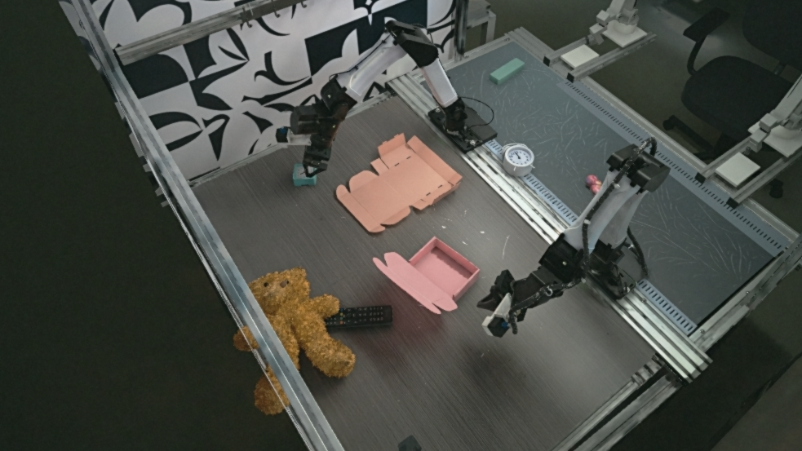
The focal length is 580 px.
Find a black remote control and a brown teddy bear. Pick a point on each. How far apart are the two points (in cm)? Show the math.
Black remote control: at (343, 319), depth ≈ 135.9 cm
Brown teddy bear: at (283, 311), depth ≈ 131.3 cm
Offset in the image plane ≈ 12.9 cm
Depth offset = 135.9 − 131.3 = 4.6 cm
Straight-line distance = √(offset in the image plane² + depth offset²) = √(12.9² + 4.6²) = 13.7 cm
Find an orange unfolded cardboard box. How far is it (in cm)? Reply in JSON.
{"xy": [421, 180], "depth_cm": 168.0}
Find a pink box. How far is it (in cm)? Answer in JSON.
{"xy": [445, 281], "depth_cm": 146.4}
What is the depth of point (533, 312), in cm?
142.2
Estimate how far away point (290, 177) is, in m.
1.665
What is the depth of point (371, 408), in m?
1.250
